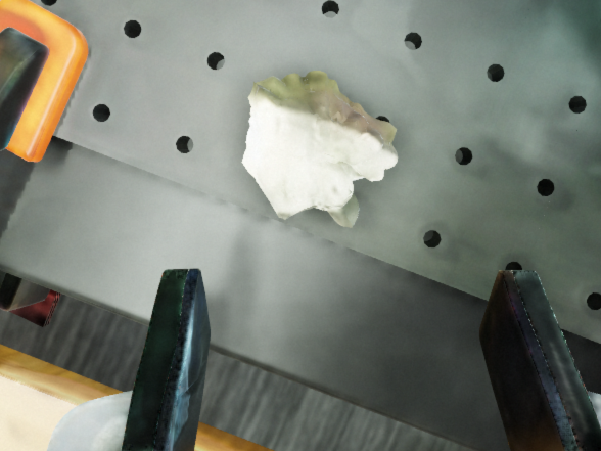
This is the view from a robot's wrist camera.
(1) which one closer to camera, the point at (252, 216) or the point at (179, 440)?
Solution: The point at (179, 440).
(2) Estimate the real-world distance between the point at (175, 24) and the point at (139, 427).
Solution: Approx. 12.0cm.
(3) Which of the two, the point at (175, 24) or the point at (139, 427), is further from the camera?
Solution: The point at (175, 24).
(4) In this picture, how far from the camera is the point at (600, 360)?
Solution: Approx. 19.2cm.
